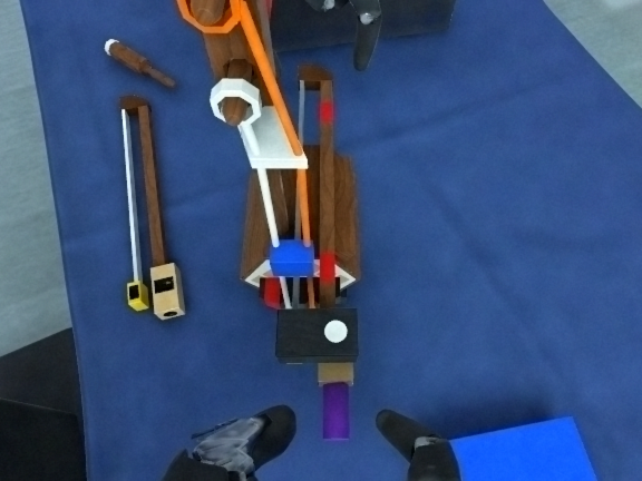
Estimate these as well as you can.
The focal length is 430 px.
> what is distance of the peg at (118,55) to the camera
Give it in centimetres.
Maybe 45.6 centimetres.
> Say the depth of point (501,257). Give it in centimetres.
35.7 centimetres, roughly.
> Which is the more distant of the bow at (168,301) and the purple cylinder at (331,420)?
The bow, by depth.
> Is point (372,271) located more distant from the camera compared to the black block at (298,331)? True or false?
True.
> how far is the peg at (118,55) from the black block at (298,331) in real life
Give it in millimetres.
My estimate is 392 millimetres.
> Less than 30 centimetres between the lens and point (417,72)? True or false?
False.
